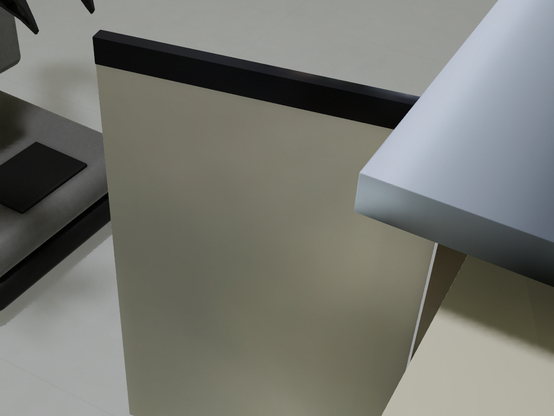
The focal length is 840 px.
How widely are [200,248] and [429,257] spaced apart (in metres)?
0.31

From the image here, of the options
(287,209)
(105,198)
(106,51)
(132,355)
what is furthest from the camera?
(105,198)

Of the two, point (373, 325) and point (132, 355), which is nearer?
point (373, 325)

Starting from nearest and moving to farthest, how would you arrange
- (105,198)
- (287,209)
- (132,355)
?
(287,209)
(132,355)
(105,198)

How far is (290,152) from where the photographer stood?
99.8cm

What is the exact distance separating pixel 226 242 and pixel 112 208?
16.6 cm

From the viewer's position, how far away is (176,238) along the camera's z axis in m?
1.15

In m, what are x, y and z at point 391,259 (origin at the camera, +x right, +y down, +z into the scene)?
(0.143, 0.064, 1.050)

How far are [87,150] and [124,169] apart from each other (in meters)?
0.81

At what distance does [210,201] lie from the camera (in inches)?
42.77

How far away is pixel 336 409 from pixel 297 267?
27.8 centimetres

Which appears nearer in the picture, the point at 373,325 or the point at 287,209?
the point at 287,209

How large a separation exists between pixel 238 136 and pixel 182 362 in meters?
0.45

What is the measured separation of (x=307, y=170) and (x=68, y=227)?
3.066 feet

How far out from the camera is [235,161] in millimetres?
1032

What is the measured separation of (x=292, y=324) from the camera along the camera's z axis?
1.18 metres

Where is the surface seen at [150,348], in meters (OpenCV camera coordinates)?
(-0.198, 0.218, 1.313)

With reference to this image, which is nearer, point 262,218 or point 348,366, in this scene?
point 262,218

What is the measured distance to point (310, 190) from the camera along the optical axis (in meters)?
1.02

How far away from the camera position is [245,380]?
1.29m

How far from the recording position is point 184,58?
0.96 m

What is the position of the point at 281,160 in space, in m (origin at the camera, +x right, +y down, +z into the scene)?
(0.006, -0.057, 1.010)

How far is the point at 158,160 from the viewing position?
107.1 cm
